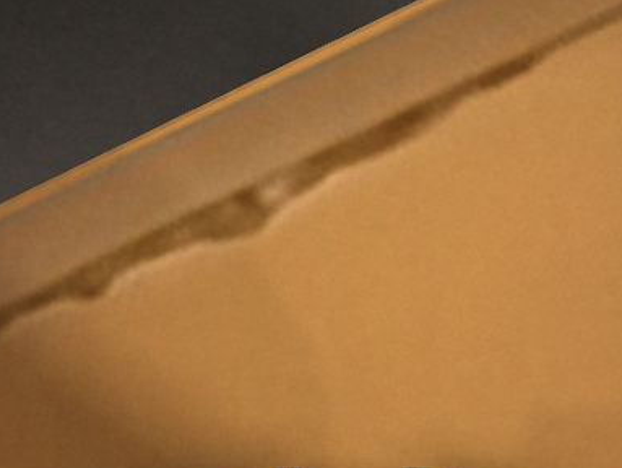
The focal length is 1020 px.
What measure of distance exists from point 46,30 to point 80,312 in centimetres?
46.7

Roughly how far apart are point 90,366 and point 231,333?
0.03m

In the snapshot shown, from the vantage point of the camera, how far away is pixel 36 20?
60.9 centimetres

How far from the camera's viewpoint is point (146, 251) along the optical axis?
178mm

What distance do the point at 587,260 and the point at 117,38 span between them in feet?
1.56

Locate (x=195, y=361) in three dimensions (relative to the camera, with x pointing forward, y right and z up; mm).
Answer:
(176, -20, -22)

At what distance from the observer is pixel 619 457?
6.84 inches

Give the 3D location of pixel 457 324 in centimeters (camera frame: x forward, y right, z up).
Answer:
(17.6, 2.5, -1.6)

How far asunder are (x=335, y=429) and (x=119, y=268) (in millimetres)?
47

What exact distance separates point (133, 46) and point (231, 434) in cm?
46.5

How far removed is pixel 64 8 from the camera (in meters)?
0.61

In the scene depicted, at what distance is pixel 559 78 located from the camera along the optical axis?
0.18m

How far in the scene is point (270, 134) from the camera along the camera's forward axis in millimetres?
180

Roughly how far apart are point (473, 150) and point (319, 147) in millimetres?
27

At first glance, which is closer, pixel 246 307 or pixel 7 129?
pixel 246 307

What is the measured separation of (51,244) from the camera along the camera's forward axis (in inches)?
7.02

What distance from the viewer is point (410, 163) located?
17.9cm

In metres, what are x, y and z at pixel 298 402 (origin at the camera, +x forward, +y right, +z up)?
(0.175, -0.002, -0.029)

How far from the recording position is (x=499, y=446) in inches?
6.85

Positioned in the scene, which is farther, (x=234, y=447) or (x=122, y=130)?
(x=122, y=130)

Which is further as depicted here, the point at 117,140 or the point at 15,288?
the point at 117,140
